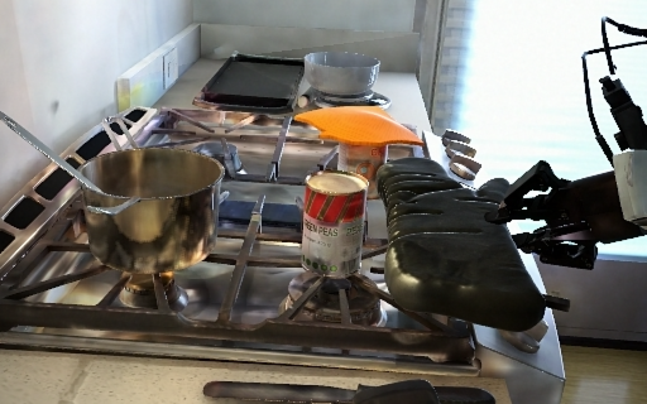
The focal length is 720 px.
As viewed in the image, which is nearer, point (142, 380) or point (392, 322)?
point (142, 380)

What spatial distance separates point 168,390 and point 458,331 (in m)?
0.30

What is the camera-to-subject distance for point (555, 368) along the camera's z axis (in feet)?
2.57

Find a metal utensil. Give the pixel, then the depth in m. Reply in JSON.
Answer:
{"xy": [48, 152], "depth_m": 0.788}

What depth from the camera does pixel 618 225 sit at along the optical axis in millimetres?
718

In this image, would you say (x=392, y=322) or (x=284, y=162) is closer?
(x=392, y=322)

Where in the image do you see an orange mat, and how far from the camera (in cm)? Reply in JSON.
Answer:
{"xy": [372, 123], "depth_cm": 104.2}

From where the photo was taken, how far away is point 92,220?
2.690ft

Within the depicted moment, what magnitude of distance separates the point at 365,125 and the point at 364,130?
18 millimetres

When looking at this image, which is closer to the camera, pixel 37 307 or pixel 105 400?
pixel 105 400

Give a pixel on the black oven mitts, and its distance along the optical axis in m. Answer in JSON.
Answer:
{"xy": [453, 241], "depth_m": 0.775}

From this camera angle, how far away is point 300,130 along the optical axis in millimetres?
1515

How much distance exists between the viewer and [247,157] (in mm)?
1432

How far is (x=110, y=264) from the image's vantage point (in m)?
0.83

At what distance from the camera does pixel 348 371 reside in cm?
76.2

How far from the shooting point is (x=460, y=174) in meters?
1.26

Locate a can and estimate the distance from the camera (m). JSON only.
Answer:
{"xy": [325, 198], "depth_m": 0.812}

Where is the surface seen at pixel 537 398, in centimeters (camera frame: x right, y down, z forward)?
(23.1, 21.2, 77.8)

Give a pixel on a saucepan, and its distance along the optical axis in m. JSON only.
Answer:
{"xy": [188, 179], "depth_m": 0.940}

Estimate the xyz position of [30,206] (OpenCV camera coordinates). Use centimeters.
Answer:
(-38.5, 0.6, 95.0)

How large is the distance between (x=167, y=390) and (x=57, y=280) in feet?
0.65

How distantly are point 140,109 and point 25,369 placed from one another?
76.8 centimetres
